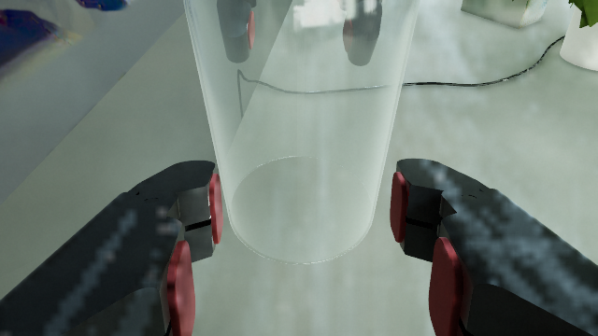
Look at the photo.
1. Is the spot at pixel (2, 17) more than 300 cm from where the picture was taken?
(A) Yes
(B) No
(B) No
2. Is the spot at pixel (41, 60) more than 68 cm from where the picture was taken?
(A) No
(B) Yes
(B) Yes
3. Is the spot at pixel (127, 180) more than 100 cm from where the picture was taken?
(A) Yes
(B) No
(A) Yes
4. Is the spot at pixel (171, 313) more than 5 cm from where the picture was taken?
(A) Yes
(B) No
(A) Yes
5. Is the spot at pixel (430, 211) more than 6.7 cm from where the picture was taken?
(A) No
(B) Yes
(B) Yes
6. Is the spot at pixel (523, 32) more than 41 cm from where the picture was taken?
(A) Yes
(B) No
(A) Yes
